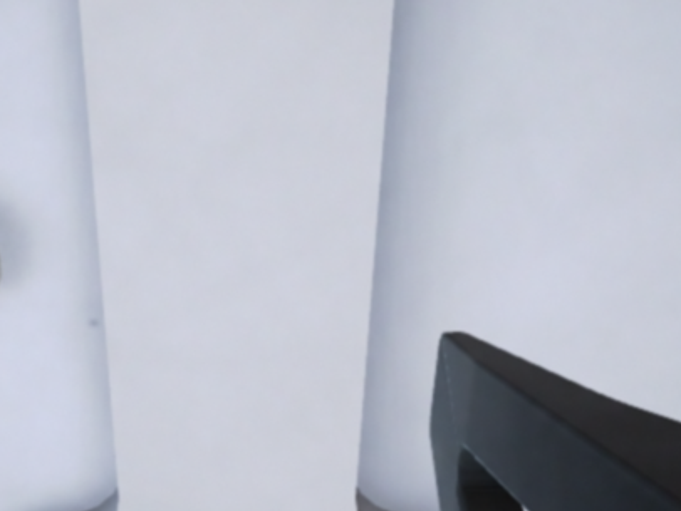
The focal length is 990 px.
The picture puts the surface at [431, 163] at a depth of 20.1 centimeters.
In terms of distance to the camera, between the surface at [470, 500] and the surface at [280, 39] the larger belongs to the surface at [280, 39].
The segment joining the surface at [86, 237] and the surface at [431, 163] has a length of 7.2 centimeters.
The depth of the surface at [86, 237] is 20.2 centimeters.
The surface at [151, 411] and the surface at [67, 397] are 2.6 centimeters apart.
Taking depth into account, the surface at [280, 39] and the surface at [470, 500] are 9.6 centimeters apart.
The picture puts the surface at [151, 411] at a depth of 20.6 centimeters.
